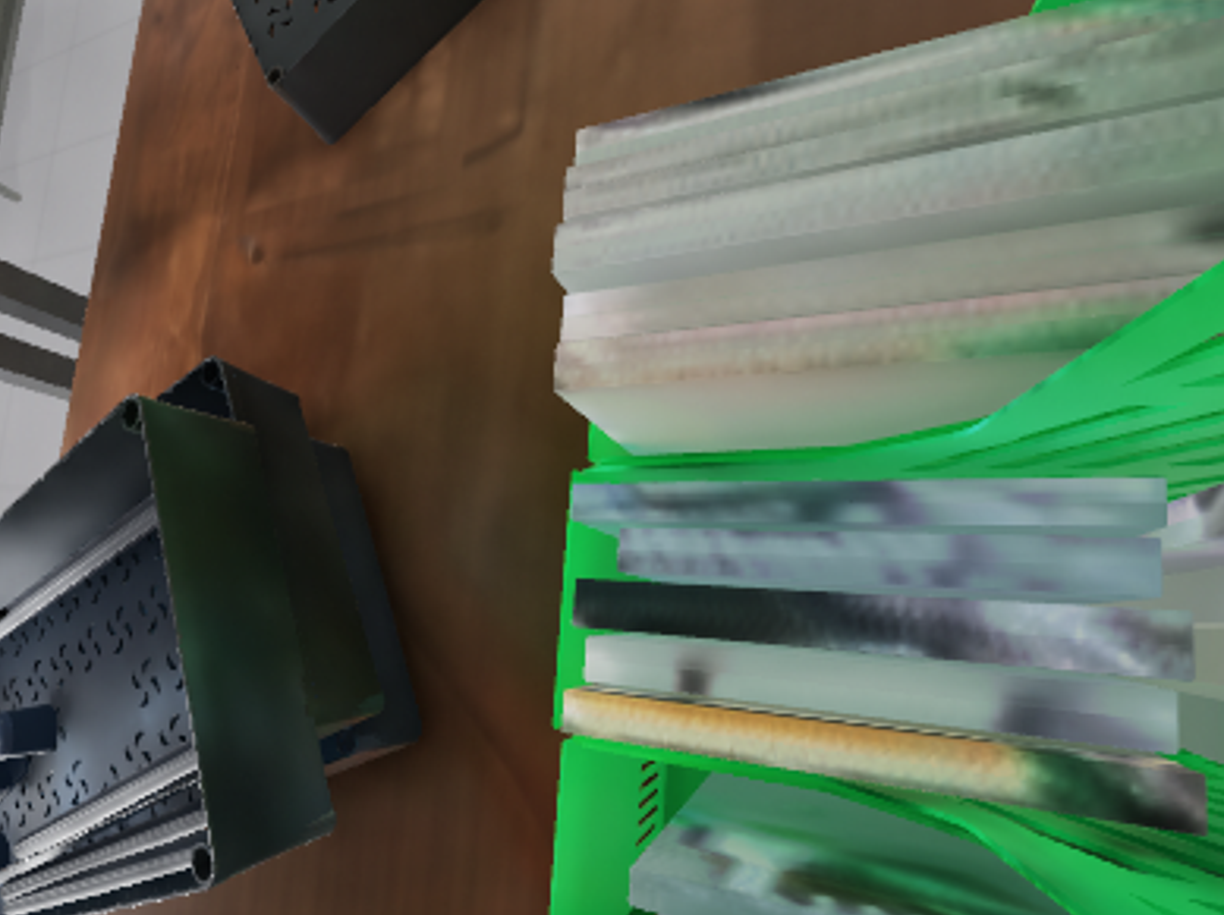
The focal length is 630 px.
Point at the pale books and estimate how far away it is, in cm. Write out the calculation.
Position in the image: (1143, 155)
Endpoints: (1063, 129), (1081, 219)
Apparent size = √((1081 − 1063)² + (219 − 129)²) = 92 px
Physical size ≈ 1.8 cm
Distance = focal length × physical size / apparent size = 630 × 1.8 / 92 = 12.3 cm
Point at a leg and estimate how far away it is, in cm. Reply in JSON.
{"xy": [29, 608], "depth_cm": 43.1}
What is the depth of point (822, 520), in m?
0.182
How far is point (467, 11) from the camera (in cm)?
46.9
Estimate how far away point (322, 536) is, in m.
0.373
